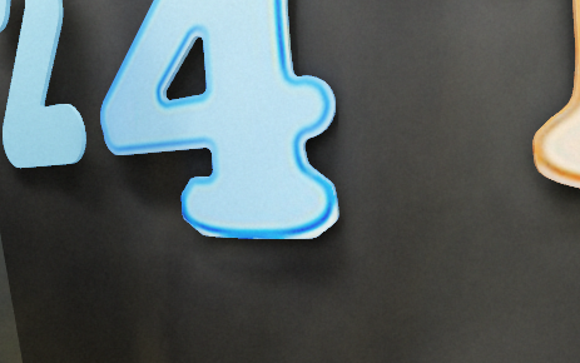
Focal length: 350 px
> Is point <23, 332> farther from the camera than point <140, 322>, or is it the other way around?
Point <23, 332> is farther.
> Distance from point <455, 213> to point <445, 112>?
Best guess: 7.9 cm.
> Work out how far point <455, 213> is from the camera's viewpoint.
It's 29.2 cm away.
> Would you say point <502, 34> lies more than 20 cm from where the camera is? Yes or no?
Yes
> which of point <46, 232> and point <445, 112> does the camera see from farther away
Point <46, 232> is farther.
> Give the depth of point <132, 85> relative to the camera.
Looks like 34.3 cm.
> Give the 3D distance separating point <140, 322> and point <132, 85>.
It's about 25.2 cm.
